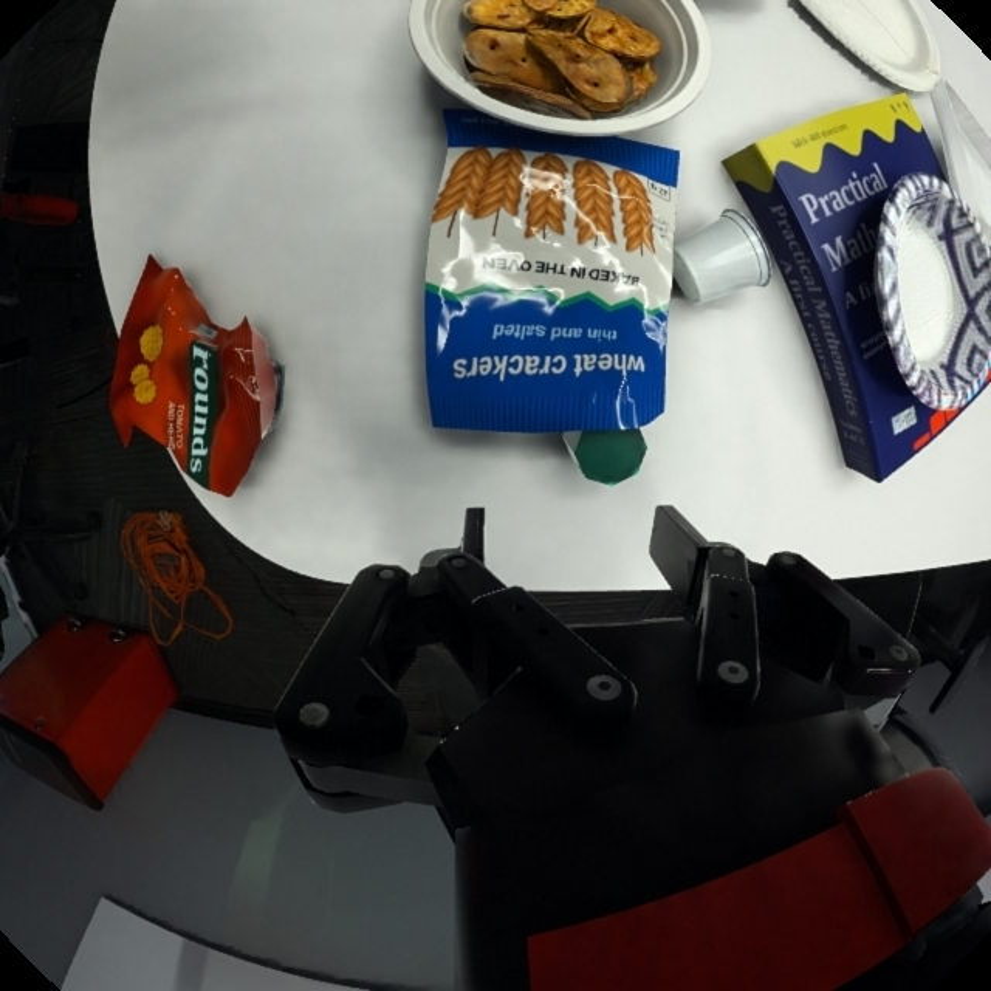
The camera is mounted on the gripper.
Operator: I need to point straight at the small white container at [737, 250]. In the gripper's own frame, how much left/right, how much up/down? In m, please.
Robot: 0.102 m to the right, then 0.121 m up
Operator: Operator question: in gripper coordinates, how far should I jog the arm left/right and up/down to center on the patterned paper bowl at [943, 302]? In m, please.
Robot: 0.291 m to the right, then 0.129 m up
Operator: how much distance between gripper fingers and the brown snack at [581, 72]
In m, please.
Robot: 0.231 m
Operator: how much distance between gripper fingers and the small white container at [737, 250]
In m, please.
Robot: 0.172 m
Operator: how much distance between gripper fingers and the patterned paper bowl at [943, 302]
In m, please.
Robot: 0.325 m
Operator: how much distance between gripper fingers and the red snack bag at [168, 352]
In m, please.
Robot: 0.249 m
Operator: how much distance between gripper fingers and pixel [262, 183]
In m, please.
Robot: 0.268 m
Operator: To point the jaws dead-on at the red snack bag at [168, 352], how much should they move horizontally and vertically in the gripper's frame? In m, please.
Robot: 0.223 m to the left, then 0.072 m up
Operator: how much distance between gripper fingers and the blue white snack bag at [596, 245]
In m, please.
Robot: 0.145 m
